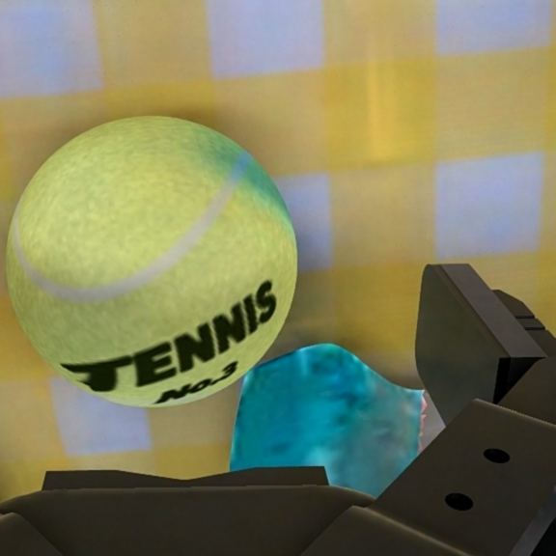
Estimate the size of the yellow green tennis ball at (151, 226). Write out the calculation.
Physical size ≈ 6.1 cm
Edges: (151, 115), (151, 407)
Size in pixels = 407 - 115 = 292 px
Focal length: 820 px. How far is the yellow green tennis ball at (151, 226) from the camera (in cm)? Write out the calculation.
Distance from the camera = focal length × physical size / size in pixels = 820 × 6.1 / 292 = 17.1 cm
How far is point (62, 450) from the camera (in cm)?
24.7
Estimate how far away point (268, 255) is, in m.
0.167
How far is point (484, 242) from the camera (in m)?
0.222
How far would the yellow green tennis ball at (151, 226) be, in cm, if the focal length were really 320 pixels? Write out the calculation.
Distance from the camera = focal length × physical size / size in pixels = 320 × 6.1 / 292 = 6.7 cm
